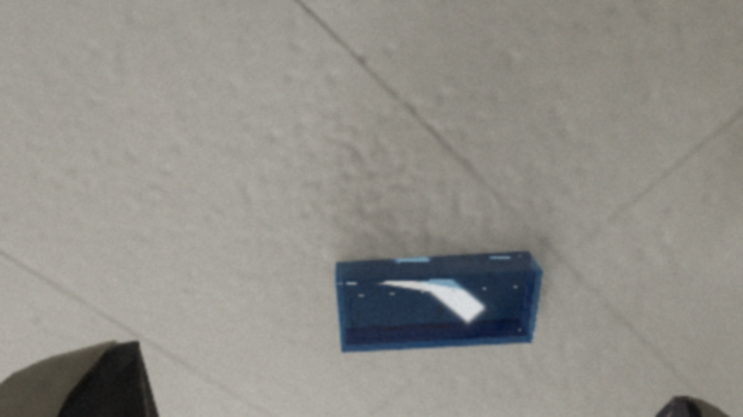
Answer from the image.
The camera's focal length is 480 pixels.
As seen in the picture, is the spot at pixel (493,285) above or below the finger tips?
above

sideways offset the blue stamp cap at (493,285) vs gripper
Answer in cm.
2.2 to the right

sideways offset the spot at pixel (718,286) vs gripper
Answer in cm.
8.4 to the right

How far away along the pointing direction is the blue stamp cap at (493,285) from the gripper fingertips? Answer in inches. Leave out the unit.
1.3

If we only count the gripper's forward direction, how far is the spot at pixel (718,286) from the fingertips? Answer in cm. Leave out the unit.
4.2

